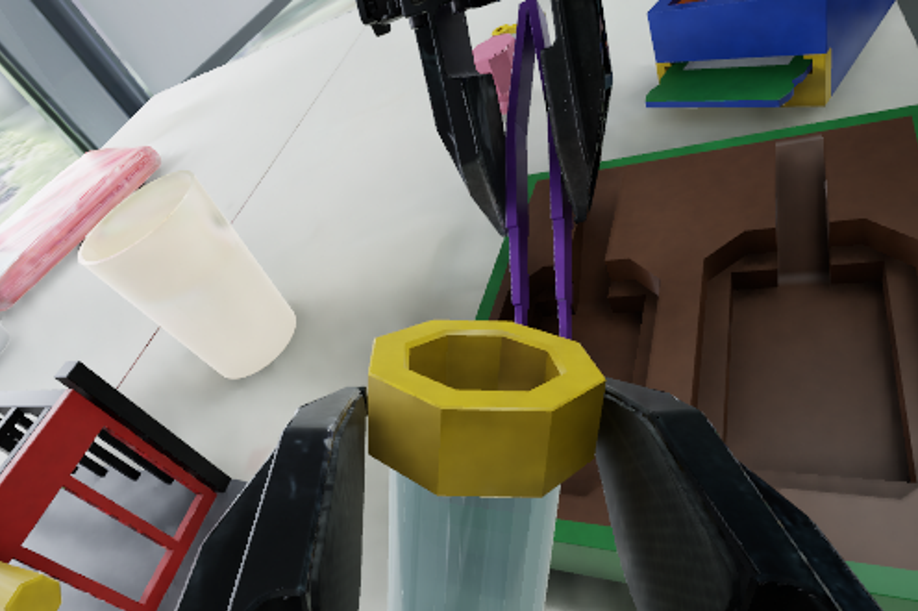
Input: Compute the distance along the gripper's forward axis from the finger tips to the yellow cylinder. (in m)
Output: 0.010 meters
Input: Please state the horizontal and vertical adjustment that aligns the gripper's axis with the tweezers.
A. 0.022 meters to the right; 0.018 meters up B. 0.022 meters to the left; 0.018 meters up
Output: A
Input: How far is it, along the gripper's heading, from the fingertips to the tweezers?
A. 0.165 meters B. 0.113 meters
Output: B
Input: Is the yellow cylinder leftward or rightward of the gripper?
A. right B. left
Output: B
